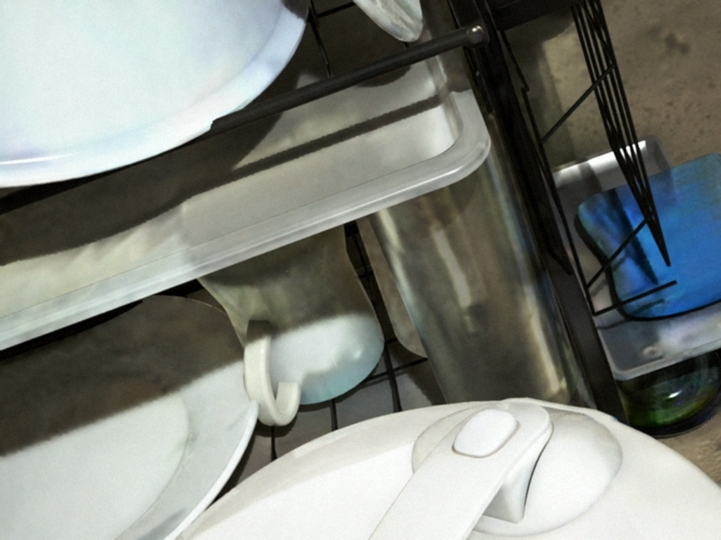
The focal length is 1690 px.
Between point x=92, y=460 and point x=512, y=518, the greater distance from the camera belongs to point x=92, y=460.
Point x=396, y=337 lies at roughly 1006 mm from the camera.
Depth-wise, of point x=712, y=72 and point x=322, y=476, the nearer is point x=322, y=476.
